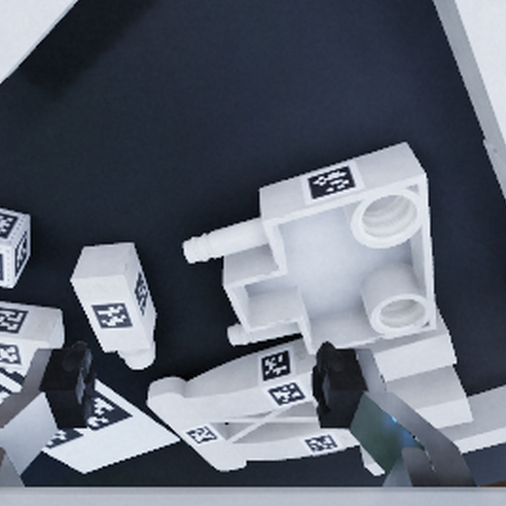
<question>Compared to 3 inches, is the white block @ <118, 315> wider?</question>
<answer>No.</answer>
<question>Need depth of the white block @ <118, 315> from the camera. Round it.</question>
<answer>About 10 inches.</answer>
